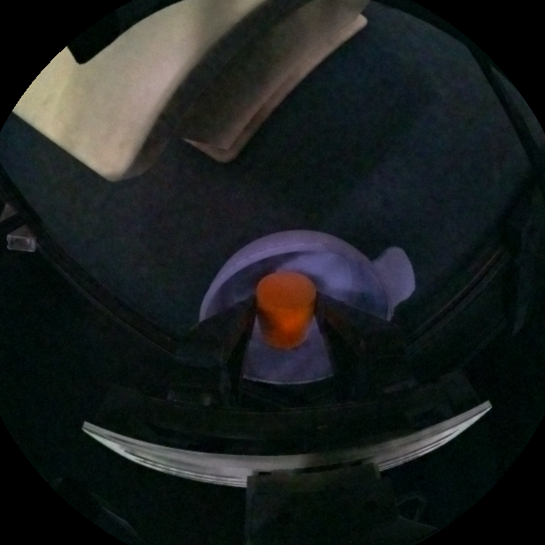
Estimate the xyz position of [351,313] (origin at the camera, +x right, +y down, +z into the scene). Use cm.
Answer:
(4.0, 2.1, 10.2)

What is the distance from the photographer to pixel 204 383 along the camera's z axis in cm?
6.6

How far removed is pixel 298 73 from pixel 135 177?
0.422 feet

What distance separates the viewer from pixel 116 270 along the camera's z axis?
158 millimetres

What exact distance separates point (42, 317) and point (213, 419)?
0.194 meters

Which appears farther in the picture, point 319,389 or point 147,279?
point 319,389

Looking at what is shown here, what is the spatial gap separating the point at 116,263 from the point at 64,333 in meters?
0.085

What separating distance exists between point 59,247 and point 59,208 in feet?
0.135

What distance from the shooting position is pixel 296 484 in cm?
2.6

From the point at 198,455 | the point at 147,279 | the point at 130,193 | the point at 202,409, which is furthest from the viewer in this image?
the point at 147,279

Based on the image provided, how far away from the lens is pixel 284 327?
12.4 cm

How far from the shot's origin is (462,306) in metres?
0.163

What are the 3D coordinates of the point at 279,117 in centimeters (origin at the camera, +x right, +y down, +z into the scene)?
(0.4, -9.5, 10.5)

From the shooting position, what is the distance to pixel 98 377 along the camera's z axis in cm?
12.2

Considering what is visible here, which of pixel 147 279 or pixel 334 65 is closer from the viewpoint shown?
pixel 334 65

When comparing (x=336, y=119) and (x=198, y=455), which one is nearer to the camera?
(x=198, y=455)

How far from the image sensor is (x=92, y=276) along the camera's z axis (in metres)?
0.157

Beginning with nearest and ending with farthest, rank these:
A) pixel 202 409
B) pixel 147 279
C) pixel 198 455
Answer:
pixel 198 455
pixel 202 409
pixel 147 279

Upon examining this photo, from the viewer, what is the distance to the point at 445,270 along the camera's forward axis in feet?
0.530

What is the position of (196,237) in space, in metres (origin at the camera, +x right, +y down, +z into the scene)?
(-0.055, -0.026, 0.145)

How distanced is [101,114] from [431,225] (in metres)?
0.200

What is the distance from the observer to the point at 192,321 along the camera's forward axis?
0.187 metres
